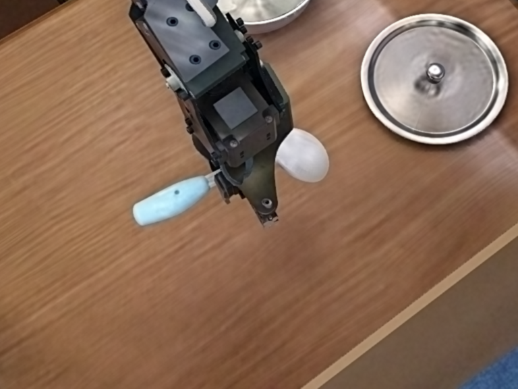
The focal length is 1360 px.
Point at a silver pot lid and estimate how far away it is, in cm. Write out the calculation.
Location: (450, 59)
Endpoints: (360, 79), (508, 79)
Apparent span = 508 − 360 = 148 px
Real span ≈ 9.9 cm
Depth = focal length × real span / apparent span = 1360 × 9.9 / 148 = 91.0 cm
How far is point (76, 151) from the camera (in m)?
0.916
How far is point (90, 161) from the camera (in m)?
0.913
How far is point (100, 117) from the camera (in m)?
0.925
